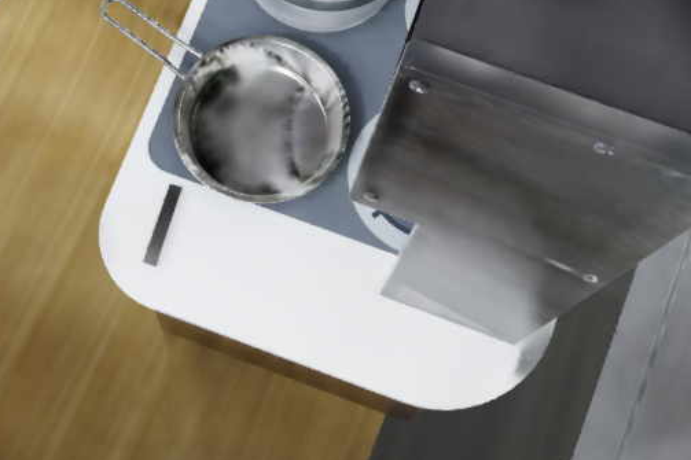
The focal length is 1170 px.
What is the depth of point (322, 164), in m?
0.81
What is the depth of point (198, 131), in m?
0.83
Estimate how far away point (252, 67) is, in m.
0.84
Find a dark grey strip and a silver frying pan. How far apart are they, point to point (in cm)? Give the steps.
Dark grey strip: at (157, 232), depth ≈ 80.1 cm
Silver frying pan: at (236, 110), depth ≈ 83.2 cm
Gap in the image plane ≈ 10.0 cm
Depth gap = 83.2 − 80.1 = 3.1 cm
Straight-line distance = √(gap in the image plane² + depth gap²) = √(10.0² + 3.1²) = 10.5 cm
